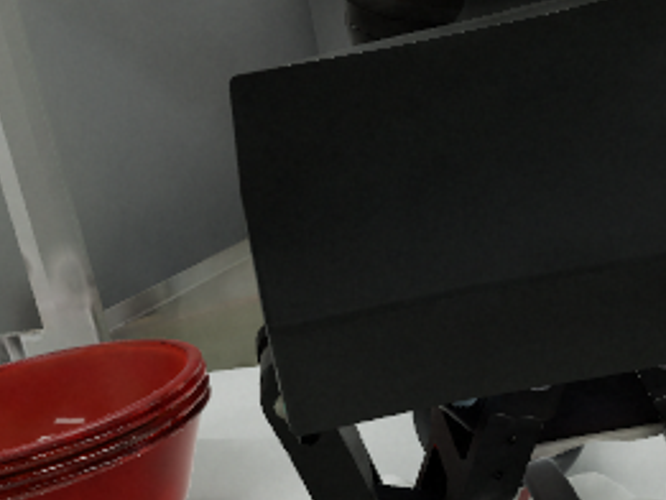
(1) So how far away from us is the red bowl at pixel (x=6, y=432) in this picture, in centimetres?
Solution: About 49.3 centimeters
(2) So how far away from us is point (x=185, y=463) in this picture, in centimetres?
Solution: About 42.0 centimeters
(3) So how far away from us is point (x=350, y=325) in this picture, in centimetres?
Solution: About 9.3 centimeters
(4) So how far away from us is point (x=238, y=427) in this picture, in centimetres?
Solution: About 56.4 centimeters
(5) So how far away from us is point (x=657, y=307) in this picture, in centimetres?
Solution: About 9.9 centimeters
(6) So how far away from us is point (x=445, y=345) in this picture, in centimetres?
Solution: About 9.8 centimeters
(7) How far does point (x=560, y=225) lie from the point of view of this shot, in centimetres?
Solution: About 9.7 centimeters
